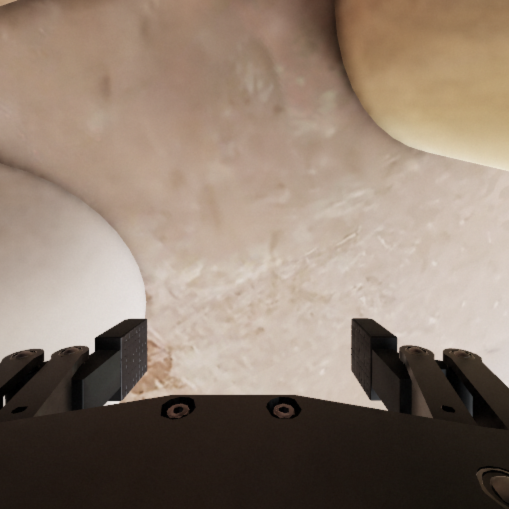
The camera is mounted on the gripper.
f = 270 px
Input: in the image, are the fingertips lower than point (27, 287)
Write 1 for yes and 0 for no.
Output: 1.
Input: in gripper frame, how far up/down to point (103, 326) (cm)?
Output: Shift 1.9 centimetres down.
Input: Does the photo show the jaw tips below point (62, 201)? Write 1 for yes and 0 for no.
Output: 1.
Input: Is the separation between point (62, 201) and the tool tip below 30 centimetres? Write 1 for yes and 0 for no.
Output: 1
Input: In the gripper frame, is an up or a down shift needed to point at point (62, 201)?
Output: Shift up.
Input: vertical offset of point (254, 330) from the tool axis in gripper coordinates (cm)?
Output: Move the gripper 6.6 centimetres down.
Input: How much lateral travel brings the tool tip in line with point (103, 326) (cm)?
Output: Just about 9.2 centimetres to the left.
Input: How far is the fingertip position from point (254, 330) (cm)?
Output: That's about 20.7 centimetres.
